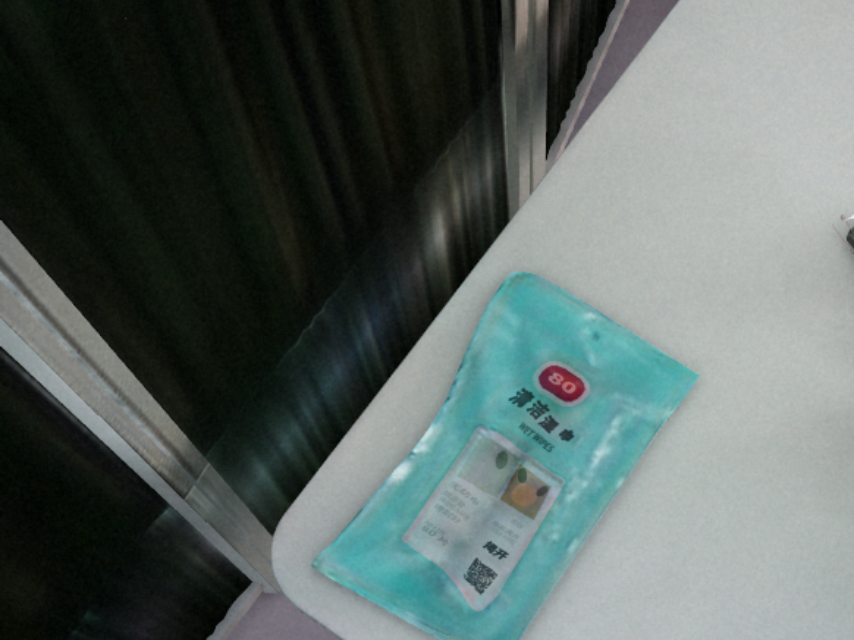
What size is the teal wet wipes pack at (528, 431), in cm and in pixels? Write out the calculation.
Physical size ≈ 27.9 cm
Edge pixels: (409, 623), (603, 313)
Size in the image = √((603 - 409)² + (623 - 313)²) = 366 px
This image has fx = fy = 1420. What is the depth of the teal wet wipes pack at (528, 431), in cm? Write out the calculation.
Distance = focal length × physical size / size in the image = 1420 × 27.9 / 366 = 108.2 cm
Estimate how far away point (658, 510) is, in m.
1.063
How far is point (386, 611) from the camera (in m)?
1.038
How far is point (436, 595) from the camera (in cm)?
103.0
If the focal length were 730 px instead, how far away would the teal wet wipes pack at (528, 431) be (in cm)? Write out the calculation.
Distance = focal length × physical size / size in the image = 730 × 27.9 / 366 = 55.6 cm
